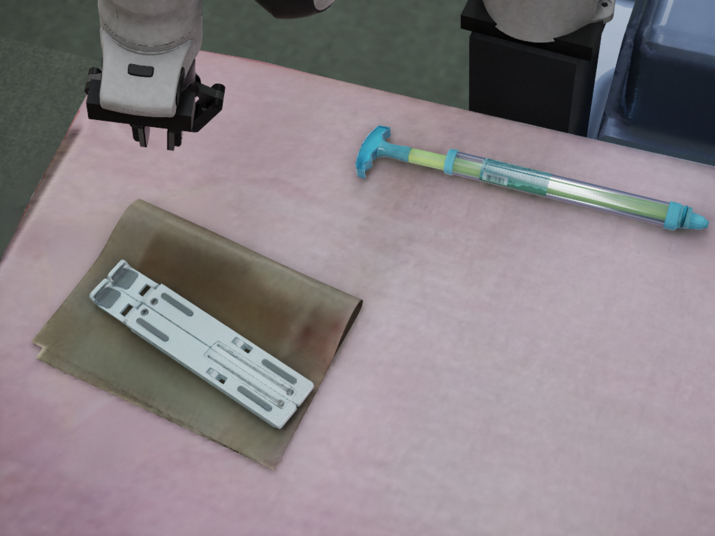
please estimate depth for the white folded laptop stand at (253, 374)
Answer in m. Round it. 1.2 metres
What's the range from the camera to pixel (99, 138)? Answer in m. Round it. 1.4 metres
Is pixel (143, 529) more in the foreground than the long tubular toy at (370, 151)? yes
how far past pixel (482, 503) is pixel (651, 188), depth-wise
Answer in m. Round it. 0.2 metres
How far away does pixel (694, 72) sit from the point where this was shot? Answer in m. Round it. 1.4 metres
